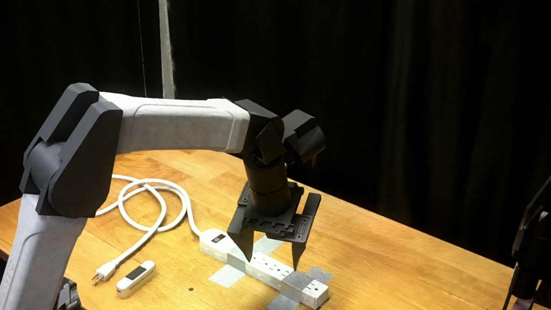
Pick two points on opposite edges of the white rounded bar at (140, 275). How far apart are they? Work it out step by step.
Real span ≈ 8.9 cm
Edges: (117, 294), (155, 263)
Span in the image = √((155 - 117)² + (294 - 263)²) = 49 px
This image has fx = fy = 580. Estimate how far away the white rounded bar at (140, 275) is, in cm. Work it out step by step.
Distance from the camera = focal length × real span / span in the image = 580 × 8.9 / 49 = 105.3 cm
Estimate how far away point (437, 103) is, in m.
1.14
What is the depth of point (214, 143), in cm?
71.1
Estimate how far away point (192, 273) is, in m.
1.10
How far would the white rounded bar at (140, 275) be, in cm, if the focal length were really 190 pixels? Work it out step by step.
Distance from the camera = focal length × real span / span in the image = 190 × 8.9 / 49 = 34.5 cm
